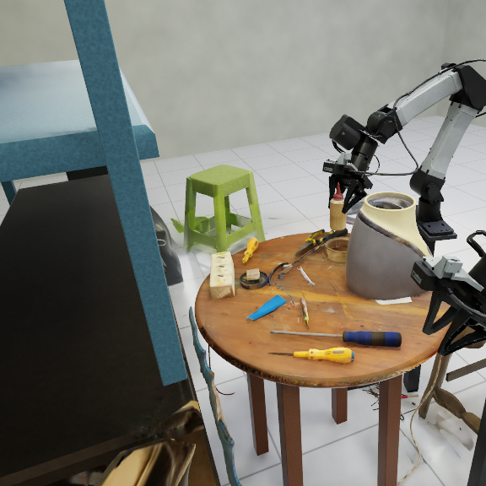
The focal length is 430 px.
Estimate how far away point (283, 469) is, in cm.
104.9
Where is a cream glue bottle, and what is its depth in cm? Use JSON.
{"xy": [335, 224], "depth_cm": 112.0}
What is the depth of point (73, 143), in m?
0.441
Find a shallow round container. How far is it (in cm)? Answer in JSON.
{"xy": [248, 283], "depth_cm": 104.7}
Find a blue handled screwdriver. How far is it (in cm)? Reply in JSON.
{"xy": [380, 338], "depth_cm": 82.0}
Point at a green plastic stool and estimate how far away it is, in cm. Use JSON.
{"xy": [238, 178], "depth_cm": 239.2}
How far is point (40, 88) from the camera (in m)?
0.829
